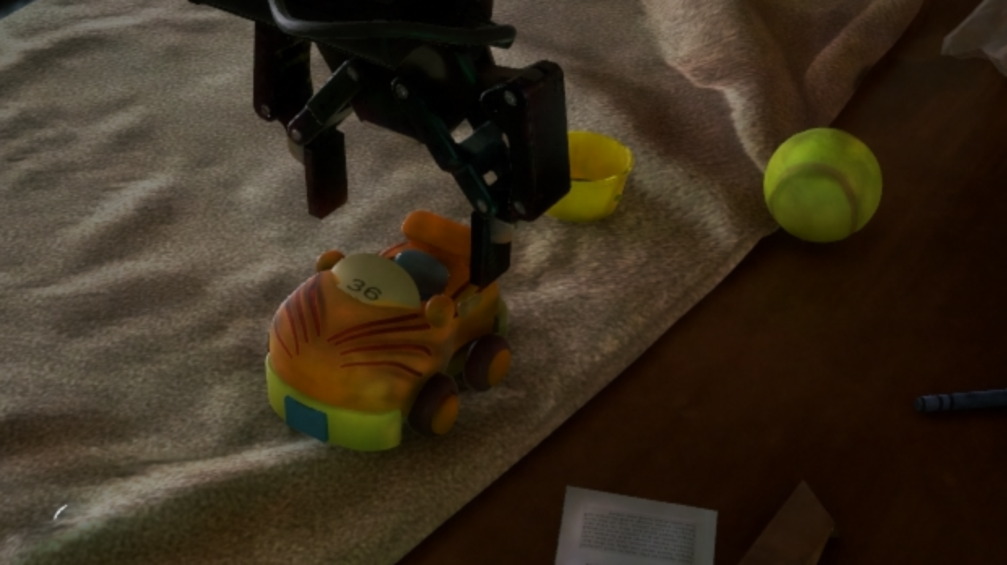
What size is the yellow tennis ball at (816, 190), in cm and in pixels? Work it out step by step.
Physical span: about 6.3 cm
Endpoints: (781, 226), (864, 143)
Apparent span = sqrt((864 - 781)^2 + (226 - 143)^2) = 117 px
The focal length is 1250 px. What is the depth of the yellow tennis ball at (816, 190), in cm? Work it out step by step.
Distance from the camera = focal length * physical span / apparent span = 1250 * 6.3 / 117 = 67.3 cm
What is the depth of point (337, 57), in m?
0.524
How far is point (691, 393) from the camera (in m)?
0.605
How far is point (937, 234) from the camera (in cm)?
72.4
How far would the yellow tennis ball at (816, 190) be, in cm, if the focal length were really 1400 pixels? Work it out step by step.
Distance from the camera = focal length * physical span / apparent span = 1400 * 6.3 / 117 = 75.4 cm
